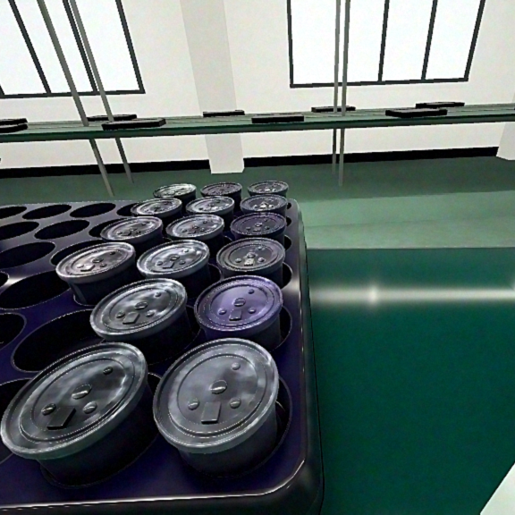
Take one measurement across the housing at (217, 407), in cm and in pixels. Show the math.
Actual size ≈ 6.6 cm
Edge pixels: (153, 413), (275, 402)
Apparent size = sqrt((275 - 153)^2 + (413 - 402)^2) = 122 px
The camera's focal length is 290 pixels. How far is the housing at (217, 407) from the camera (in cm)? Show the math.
Distance = focal length * actual size / apparent size = 290 * 6.6 / 122 = 15.7 cm
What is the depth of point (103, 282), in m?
0.291
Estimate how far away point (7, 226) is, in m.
0.483
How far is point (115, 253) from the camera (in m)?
0.322
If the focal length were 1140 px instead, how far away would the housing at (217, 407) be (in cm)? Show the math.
Distance = focal length * actual size / apparent size = 1140 * 6.6 / 122 = 61.7 cm
